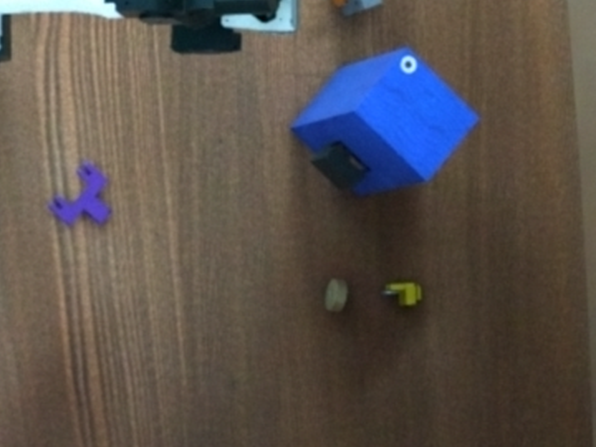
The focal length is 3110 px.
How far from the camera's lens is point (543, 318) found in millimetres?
3737

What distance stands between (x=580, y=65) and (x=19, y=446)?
831mm

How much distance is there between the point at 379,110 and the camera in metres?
3.458

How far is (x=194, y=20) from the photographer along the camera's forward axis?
311.4 centimetres

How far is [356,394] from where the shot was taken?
3.643 m

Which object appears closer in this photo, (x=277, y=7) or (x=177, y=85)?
(x=277, y=7)

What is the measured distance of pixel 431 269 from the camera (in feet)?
12.101

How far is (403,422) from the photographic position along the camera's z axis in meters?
3.662

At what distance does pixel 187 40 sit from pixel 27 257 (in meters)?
0.450

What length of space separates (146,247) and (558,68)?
57.3cm

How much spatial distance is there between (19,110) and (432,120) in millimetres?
468

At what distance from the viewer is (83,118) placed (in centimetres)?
354.5

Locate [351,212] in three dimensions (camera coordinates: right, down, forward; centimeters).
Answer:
(6.3, -1.3, 365.7)

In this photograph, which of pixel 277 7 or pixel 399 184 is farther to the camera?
pixel 399 184

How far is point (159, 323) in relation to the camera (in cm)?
356.1

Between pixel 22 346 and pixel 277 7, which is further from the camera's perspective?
pixel 22 346

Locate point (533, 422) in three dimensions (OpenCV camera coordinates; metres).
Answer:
(0.283, 0.239, 3.723)

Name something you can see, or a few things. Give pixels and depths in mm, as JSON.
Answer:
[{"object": "yoke", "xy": [95, 187], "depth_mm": 3537}, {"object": "blue box", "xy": [379, 126], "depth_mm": 3457}]
